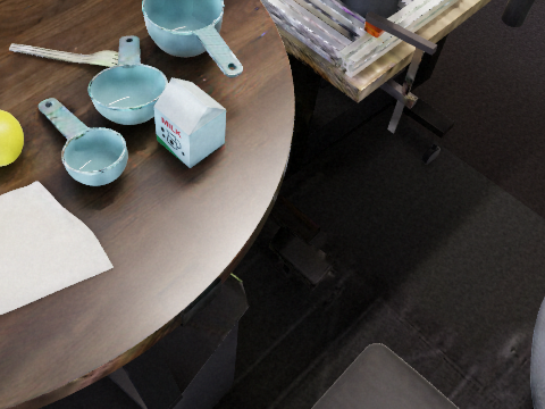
the fork near 103,59 / the small teal measuring cup near 108,161 distance ... 13.8 centimetres
sensor-to-spot at 52,122 distance ... 64.3 centimetres
farther one between the white paper napkin near 6,243 and the large teal measuring cup near 184,28 ... the large teal measuring cup
straight-line distance the large teal measuring cup near 184,28 to the milk carton near 199,132 ... 20.8 centimetres
the milk carton near 199,132 camera depth ... 61.2 centimetres
larger camera distance the spot at 75,356 or the fork near 103,59 ... the fork near 103,59
distance between the spot at 444,327 and the white paper napkin near 6,243 ... 140.7 centimetres
the small teal measuring cup near 108,161 distance to camera ... 63.7 centimetres
